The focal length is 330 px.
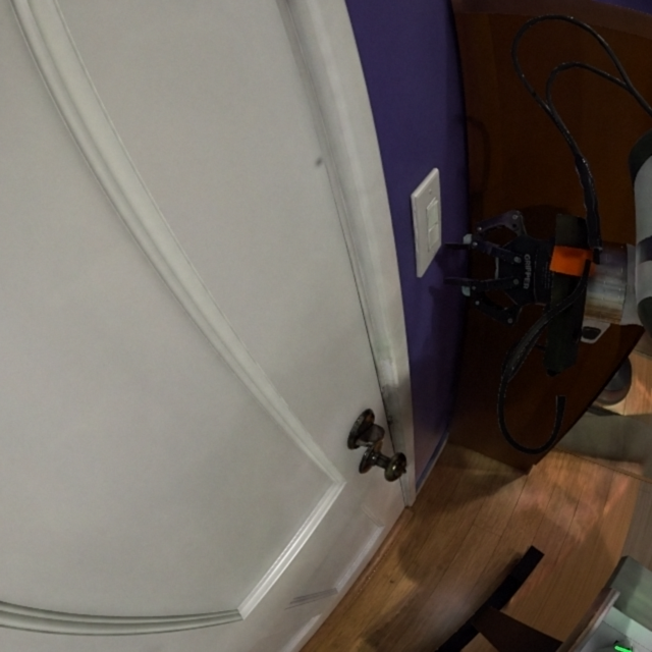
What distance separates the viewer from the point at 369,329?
363mm

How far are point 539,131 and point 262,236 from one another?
447 millimetres

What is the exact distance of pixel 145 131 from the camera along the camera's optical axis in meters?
0.116

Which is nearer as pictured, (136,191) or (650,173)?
(136,191)

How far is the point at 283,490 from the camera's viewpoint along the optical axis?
13.93 inches

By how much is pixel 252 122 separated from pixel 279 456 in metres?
0.296

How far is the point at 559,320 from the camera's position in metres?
0.243

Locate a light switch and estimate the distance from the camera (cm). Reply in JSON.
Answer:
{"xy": [423, 250], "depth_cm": 40.2}

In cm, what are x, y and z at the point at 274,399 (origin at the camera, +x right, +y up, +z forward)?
(-4.2, -6.0, 26.7)

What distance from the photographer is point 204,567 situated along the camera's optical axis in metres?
0.270

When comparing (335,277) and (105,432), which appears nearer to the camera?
(105,432)

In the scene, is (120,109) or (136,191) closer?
(120,109)

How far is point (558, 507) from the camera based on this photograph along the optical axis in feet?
3.275

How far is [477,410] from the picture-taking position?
102.7 cm

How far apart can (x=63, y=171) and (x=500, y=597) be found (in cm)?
143.3

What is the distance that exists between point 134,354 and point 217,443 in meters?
0.110

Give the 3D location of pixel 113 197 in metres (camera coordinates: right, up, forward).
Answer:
(-0.098, 0.060, 0.126)

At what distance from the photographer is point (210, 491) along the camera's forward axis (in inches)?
9.80
